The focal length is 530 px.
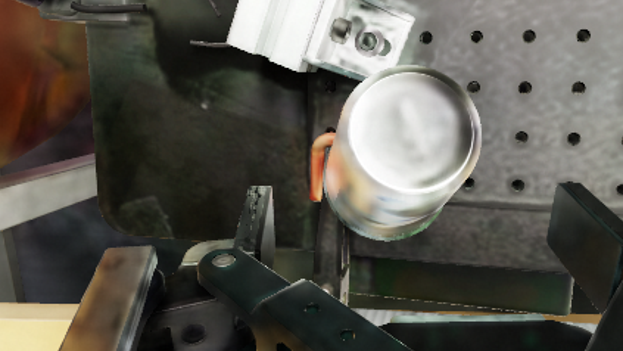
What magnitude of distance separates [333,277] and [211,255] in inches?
6.46

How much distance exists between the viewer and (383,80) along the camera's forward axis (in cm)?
19.0

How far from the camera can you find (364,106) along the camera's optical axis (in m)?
0.19

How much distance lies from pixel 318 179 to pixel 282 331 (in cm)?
20.1

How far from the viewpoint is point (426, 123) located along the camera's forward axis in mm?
187

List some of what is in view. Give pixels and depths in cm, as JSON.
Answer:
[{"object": "metallic cylinder", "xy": [402, 155], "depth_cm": 18.5}]

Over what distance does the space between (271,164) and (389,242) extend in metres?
0.09

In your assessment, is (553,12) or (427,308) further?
(427,308)

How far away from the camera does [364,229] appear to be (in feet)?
0.85

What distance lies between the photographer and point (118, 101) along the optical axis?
33.7cm

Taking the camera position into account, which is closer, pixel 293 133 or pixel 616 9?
pixel 616 9

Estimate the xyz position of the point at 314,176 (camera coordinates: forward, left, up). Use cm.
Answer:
(29.1, -0.2, 0.0)

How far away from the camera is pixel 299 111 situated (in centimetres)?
30.9

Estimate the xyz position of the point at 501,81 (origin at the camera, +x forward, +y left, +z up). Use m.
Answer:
(0.267, -0.098, 0.048)

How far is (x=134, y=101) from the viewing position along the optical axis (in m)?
0.33

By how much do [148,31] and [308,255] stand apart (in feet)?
2.88

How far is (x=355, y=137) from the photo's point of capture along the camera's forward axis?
0.612ft

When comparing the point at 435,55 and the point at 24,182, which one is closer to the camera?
the point at 435,55
